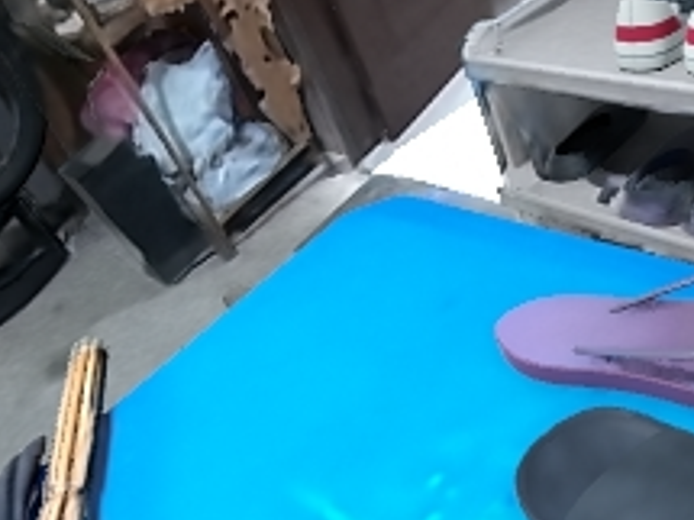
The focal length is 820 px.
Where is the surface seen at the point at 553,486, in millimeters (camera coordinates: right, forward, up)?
(116, 438, -127)

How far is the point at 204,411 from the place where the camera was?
659 mm

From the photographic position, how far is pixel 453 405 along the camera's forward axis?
55.2 cm

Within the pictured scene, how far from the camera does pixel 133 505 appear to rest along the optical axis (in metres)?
0.603

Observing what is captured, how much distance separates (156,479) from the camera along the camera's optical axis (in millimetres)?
616

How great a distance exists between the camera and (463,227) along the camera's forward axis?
72.1 centimetres

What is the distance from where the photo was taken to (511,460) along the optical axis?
493 mm

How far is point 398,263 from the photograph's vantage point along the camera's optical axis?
0.717m

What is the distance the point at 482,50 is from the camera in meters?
1.062

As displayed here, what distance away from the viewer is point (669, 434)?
405mm
